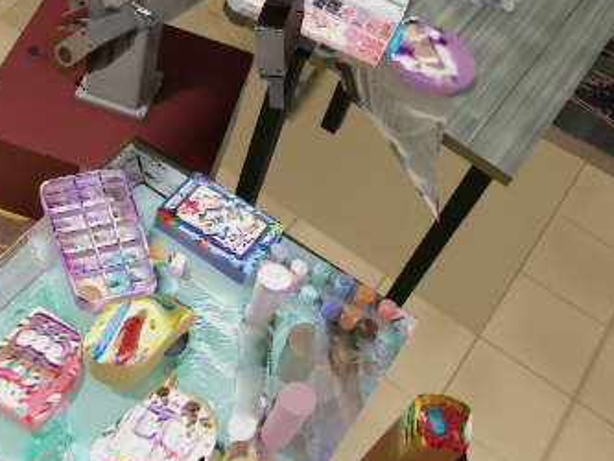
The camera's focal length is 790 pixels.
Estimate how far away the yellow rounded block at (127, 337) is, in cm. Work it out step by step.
Actual span ≈ 17.9 cm
Edges: (90, 375), (169, 297)
Span in the image = √((169 - 90)² + (375 - 297)²) = 111 px
Depth = focal length × actual span / span in the image = 790 × 17.9 / 111 = 127.4 cm
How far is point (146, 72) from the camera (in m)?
1.87
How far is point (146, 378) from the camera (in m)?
1.26
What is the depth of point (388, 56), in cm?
154.8
